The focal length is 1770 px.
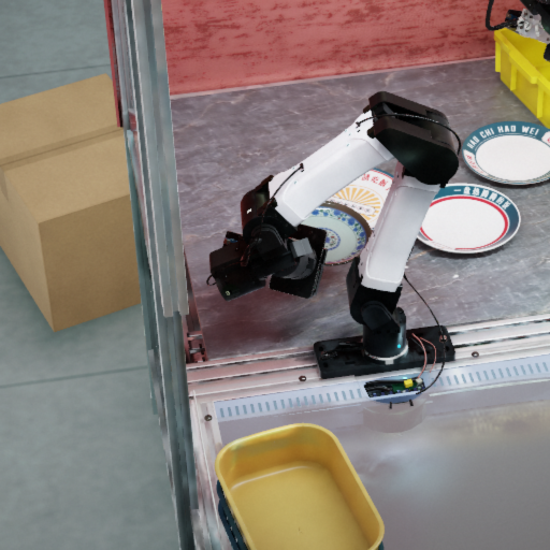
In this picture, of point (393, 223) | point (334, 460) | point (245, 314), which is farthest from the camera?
point (245, 314)

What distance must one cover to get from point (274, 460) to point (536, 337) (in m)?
0.521

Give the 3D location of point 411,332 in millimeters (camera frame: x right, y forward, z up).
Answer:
(202, 2614, -85)

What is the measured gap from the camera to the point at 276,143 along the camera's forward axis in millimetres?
3026

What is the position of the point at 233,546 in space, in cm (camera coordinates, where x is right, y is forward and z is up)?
(-5.2, 222.3, -34.1)

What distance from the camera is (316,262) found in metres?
2.542

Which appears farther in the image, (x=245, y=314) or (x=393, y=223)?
(x=245, y=314)

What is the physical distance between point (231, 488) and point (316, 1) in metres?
1.131

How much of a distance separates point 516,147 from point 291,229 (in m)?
0.713

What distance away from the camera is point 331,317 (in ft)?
8.752

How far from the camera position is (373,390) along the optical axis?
2548mm

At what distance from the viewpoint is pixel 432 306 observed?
8.789 feet

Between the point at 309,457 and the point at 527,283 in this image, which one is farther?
the point at 527,283

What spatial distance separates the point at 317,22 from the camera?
3.141 meters

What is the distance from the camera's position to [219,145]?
302.7cm

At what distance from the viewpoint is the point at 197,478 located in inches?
95.62

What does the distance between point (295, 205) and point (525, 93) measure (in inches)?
32.63
